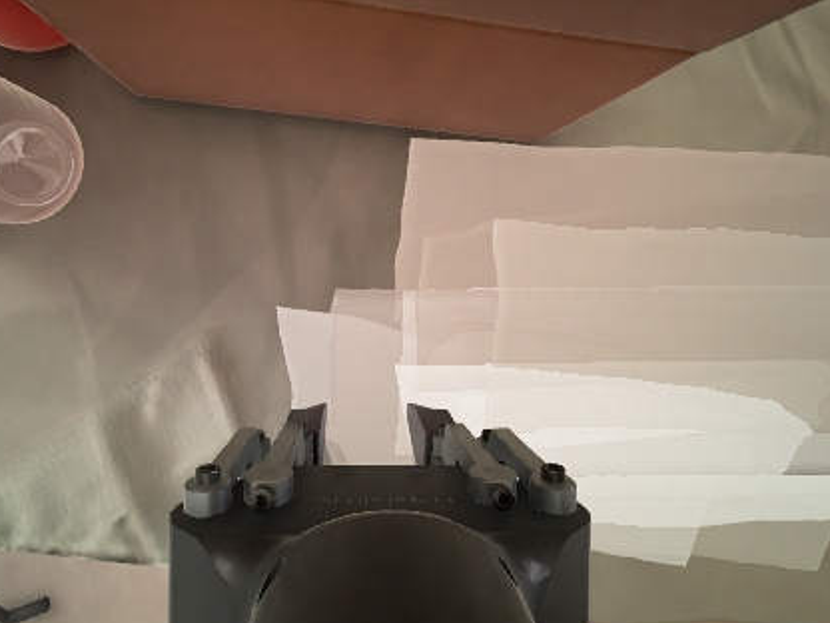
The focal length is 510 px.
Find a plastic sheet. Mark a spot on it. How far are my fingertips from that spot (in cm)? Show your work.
Where the fingertips would meet: at (366, 410), depth ~ 23.0 cm
Plastic sheet: at (659, 310), depth ~ 26.2 cm
Forward = object depth - fingertip depth = 26.2 - 23.0 = 3.2 cm
Right of the fingertips ~ 14.9 cm
Down from the fingertips ~ -4.2 cm
Straight-line distance = sqrt(forward**2 + right**2 + down**2) = sqrt(3.2**2 + 14.9**2 + (-4.2)**2) = 15.8 cm
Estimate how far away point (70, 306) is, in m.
0.27
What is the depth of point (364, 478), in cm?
13.0
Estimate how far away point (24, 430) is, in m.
0.27
